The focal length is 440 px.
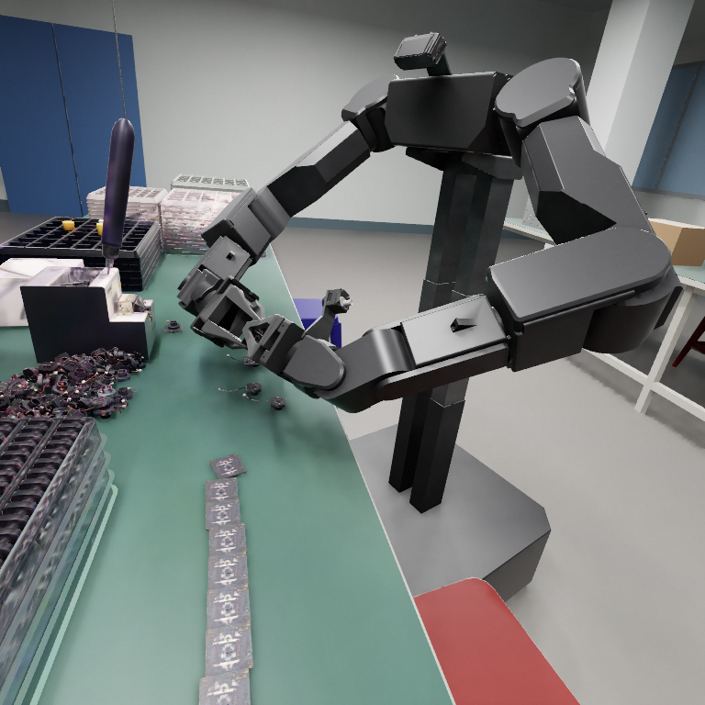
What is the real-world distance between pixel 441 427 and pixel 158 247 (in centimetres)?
107.7

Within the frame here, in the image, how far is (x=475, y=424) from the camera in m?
2.124

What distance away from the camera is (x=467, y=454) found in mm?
1495

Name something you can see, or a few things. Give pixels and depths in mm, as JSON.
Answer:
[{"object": "screw feeder machine", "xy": [93, 307], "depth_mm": 756}, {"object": "dark electric screwdriver", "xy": [113, 242], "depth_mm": 780}, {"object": "circuit board", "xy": [228, 467], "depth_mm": 578}]

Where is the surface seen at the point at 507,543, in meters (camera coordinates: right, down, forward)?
(0.409, 0.506, 1.160)

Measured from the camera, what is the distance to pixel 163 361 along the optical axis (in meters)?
0.836

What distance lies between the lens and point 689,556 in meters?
1.499

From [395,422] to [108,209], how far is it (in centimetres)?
156.1

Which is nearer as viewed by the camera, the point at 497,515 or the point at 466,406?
the point at 497,515

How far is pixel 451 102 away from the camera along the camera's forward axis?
760mm

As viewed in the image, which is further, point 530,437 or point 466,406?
point 466,406

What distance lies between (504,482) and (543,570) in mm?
309

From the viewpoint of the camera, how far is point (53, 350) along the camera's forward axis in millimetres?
769

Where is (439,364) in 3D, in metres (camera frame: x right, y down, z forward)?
(0.092, 0.013, 0.466)

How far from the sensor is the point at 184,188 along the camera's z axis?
183.3 centimetres

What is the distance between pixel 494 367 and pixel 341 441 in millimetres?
272

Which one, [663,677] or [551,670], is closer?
[551,670]

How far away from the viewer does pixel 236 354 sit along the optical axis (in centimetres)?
89.0
